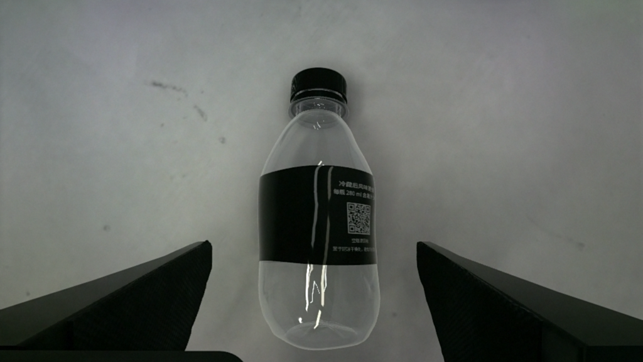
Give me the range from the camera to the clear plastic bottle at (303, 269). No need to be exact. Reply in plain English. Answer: Somewhere near 5 in.
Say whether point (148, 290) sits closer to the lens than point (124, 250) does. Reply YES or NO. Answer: YES.
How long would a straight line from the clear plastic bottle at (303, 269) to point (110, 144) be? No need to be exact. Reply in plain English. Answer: I get 6 in.
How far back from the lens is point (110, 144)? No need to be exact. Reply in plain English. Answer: The depth is 8 in.
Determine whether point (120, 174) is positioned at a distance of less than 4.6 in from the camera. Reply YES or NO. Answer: NO.
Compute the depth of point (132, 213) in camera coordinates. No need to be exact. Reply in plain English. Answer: The camera is 8 in from point (132, 213).
